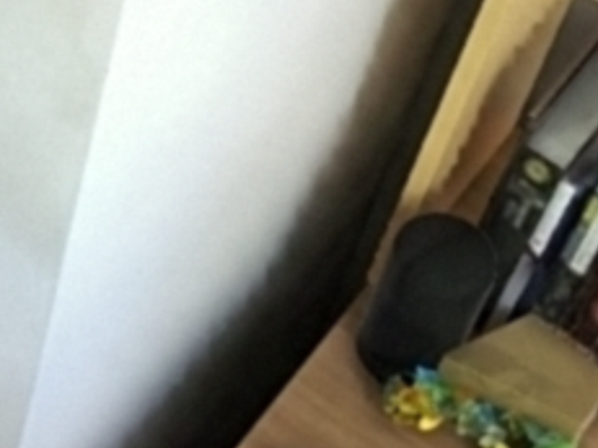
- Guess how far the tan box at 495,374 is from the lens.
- about 207 centimeters
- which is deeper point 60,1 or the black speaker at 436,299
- the black speaker at 436,299
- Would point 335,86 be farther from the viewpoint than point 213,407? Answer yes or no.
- no
